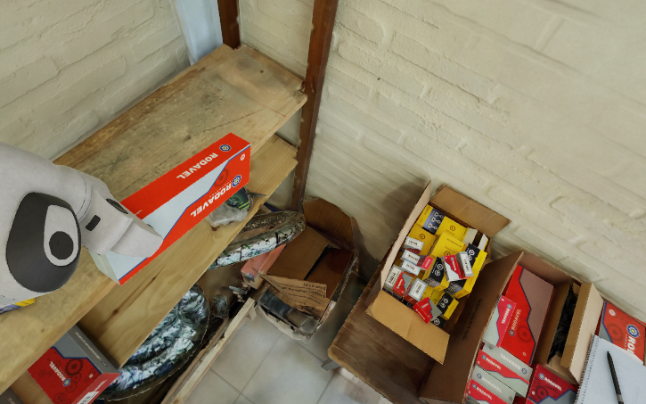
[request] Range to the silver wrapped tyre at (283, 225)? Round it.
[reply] 1.4 meters
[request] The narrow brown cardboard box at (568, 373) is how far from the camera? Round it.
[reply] 0.9 meters
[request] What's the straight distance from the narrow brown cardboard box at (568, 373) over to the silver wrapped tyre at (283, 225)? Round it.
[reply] 1.0 meters
